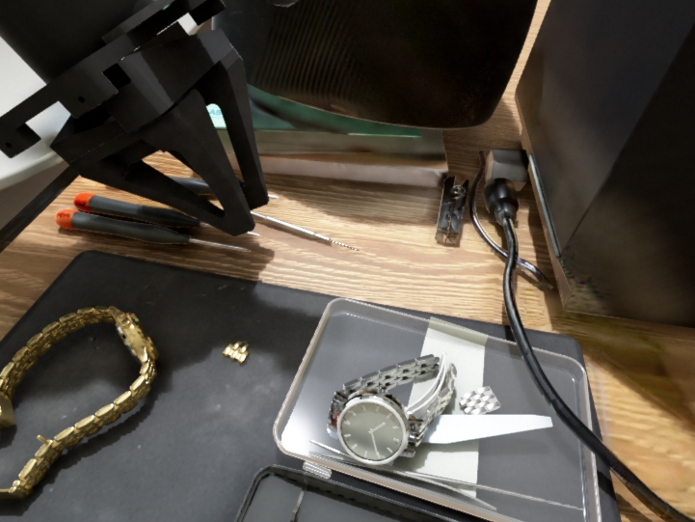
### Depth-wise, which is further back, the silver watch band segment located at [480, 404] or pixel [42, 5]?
the silver watch band segment located at [480, 404]

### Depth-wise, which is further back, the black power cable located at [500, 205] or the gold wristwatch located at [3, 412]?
the black power cable

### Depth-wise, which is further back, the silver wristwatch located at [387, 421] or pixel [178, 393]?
pixel [178, 393]

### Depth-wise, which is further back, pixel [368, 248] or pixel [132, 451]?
pixel [368, 248]

